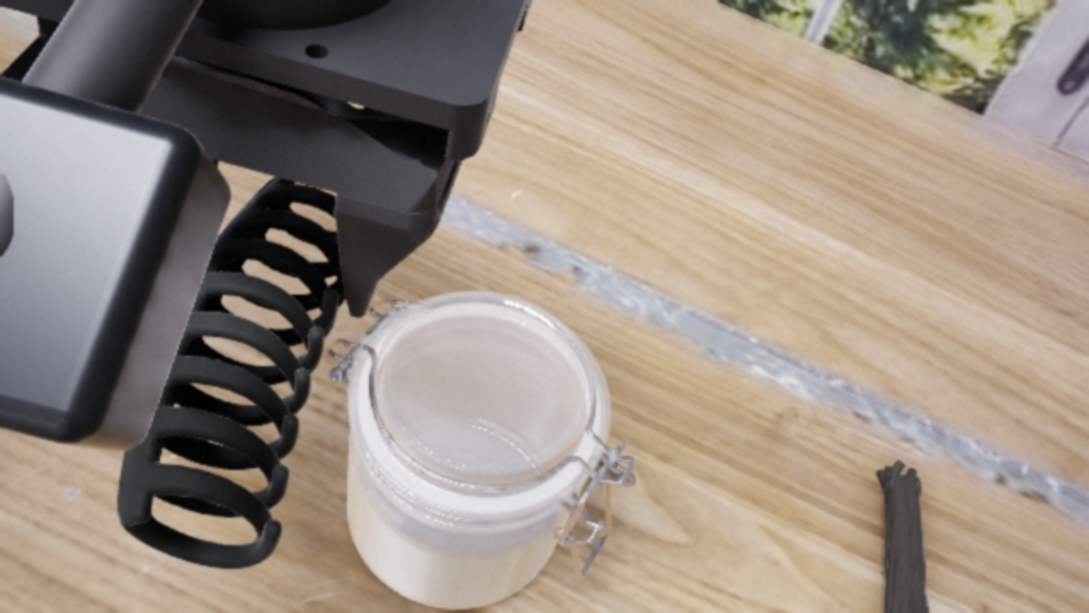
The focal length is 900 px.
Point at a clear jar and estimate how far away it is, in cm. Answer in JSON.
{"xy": [441, 489], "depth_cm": 25.2}
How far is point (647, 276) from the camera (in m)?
0.428
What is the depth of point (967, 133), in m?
0.553
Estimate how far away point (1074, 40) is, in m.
0.516
